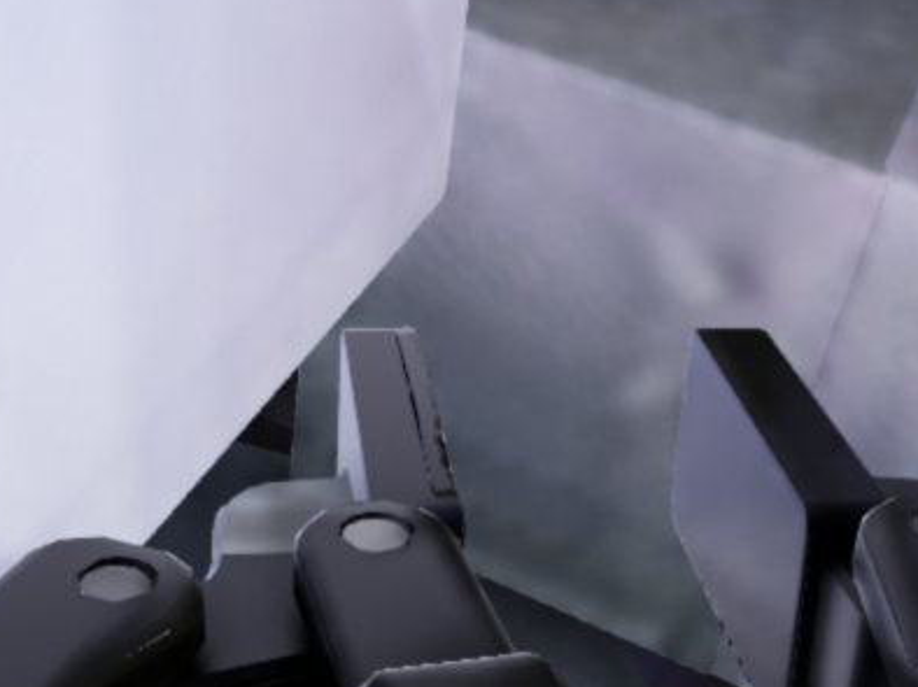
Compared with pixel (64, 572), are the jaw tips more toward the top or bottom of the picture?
top
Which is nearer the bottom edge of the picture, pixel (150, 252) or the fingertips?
the fingertips
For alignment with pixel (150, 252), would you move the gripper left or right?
left
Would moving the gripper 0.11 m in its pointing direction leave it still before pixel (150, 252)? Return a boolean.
true
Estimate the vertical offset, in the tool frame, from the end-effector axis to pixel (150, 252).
down 0.077 m
